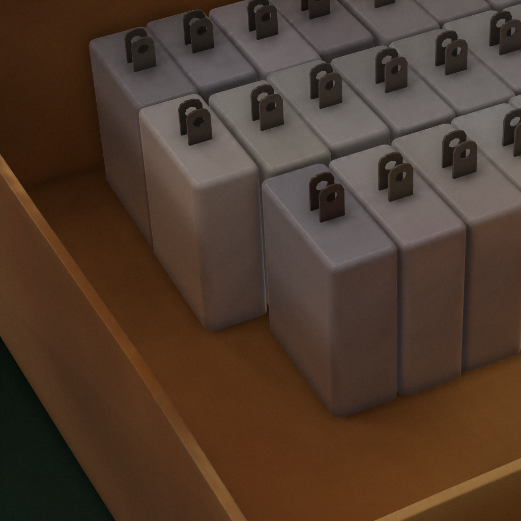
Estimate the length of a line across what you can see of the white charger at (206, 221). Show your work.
Actual size ≈ 8.0 cm
Edges: (192, 94), (219, 329)
Size in pixels = √((219 − 192)² + (329 − 94)²) = 237 px
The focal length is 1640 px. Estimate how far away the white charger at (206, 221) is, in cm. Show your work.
Distance from the camera = focal length × actual size ÷ size in pixels = 1640 × 8.0 ÷ 237 = 55.4 cm
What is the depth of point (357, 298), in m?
0.49
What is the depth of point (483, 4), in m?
0.60
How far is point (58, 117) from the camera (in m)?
0.62
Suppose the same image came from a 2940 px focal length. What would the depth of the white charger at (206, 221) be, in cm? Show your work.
Distance from the camera = focal length × actual size ÷ size in pixels = 2940 × 8.0 ÷ 237 = 99.2 cm
